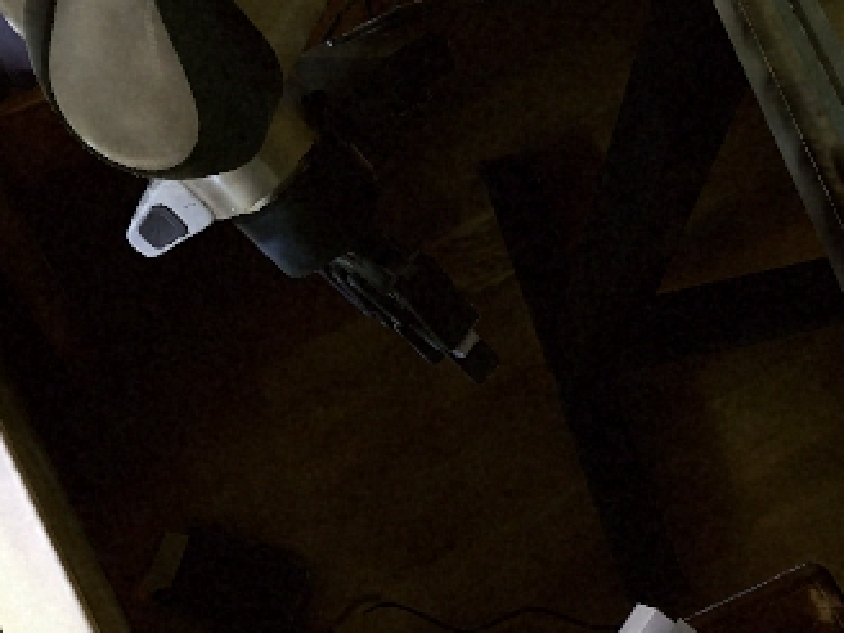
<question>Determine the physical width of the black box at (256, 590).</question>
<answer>0.10 m</answer>
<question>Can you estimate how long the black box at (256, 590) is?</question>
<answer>0.18 m</answer>
